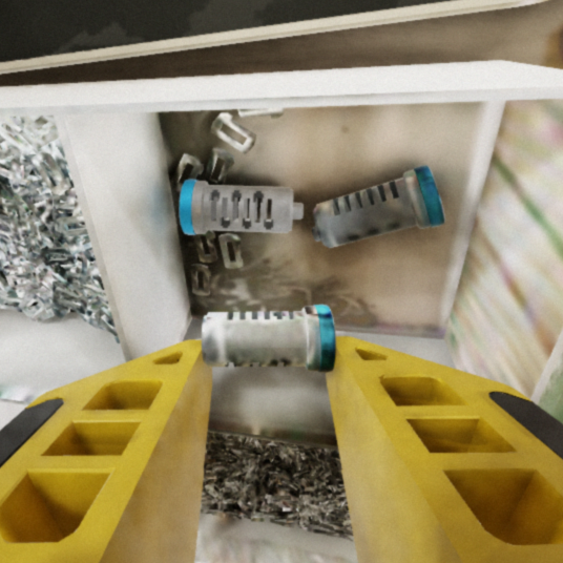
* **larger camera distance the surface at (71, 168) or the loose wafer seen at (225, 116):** The loose wafer seen at (225, 116)
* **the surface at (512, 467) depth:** 2.1in
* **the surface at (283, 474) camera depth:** 6.4in
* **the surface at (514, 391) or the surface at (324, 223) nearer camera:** The surface at (514, 391)
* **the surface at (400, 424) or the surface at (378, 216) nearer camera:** The surface at (400, 424)
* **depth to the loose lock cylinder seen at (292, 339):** 3.4in
